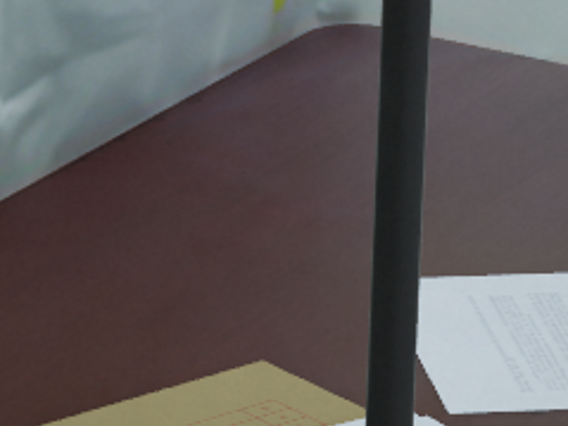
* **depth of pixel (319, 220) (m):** 3.15
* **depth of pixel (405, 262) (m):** 2.22
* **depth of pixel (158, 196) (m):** 3.18
